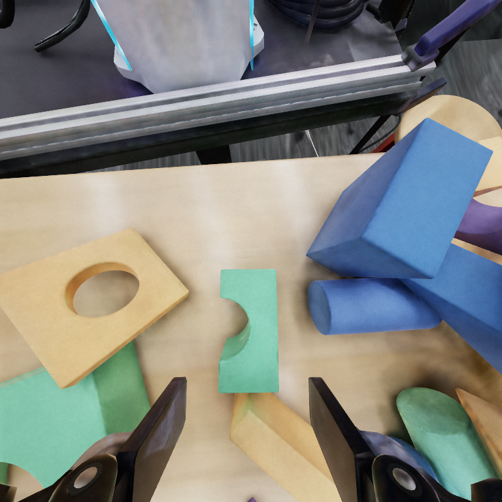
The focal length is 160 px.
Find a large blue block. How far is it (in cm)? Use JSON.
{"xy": [396, 221], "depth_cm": 7.5}
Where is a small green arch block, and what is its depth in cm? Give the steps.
Position in the image: (241, 374)
Edges: (247, 269), (248, 392)
Size in pixels = sqrt((248 - 247)**2 + (392 - 269)**2) = 123 px
Physical size ~ 7.4 cm
Distance from the camera = focal length * physical size / size in pixels = 160 * 7.4 / 123 = 9.6 cm
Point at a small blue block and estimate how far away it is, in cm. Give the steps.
Position in the image: (357, 307)
Edges: (373, 277), (376, 332)
Size in pixels = sqrt((376 - 373)**2 + (332 - 277)**2) = 55 px
Physical size ~ 3.7 cm
Distance from the camera = focal length * physical size / size in pixels = 160 * 3.7 / 55 = 10.8 cm
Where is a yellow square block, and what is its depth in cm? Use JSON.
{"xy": [60, 334], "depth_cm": 9.2}
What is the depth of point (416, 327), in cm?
11.1
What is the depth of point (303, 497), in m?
0.09
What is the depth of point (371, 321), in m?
0.11
